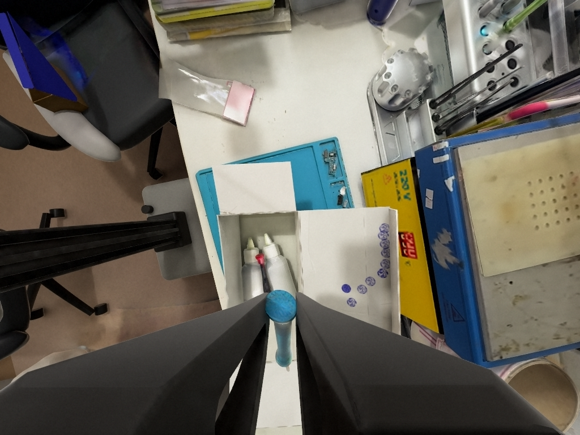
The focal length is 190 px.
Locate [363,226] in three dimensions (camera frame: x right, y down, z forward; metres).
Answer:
(0.072, 0.009, 0.188)

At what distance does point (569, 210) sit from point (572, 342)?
0.408 feet

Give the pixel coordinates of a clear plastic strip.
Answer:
[212, 94]

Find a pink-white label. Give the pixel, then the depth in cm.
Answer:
(240, 108), 30.1 cm

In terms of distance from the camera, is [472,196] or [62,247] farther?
[62,247]

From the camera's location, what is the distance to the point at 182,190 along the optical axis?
0.901m

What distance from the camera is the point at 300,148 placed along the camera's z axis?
11.99 inches

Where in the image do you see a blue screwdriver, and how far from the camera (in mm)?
(285, 306), 76 mm

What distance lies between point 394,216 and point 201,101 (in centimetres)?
32.1

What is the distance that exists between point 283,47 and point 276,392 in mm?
459

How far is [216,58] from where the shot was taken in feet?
0.988

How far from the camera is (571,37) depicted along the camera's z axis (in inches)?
9.45

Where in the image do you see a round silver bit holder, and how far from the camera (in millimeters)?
(399, 80), 261 millimeters

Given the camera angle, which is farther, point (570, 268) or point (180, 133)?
point (180, 133)

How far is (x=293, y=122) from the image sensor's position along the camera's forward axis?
307 millimetres

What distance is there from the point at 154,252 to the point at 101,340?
0.605 meters

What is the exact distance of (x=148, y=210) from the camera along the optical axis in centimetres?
87.2

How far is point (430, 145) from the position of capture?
185mm

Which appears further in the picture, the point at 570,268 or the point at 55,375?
the point at 570,268

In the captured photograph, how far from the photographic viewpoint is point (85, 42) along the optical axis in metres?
0.638

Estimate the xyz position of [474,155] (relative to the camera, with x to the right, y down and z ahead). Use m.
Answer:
(0.163, -0.055, 0.169)
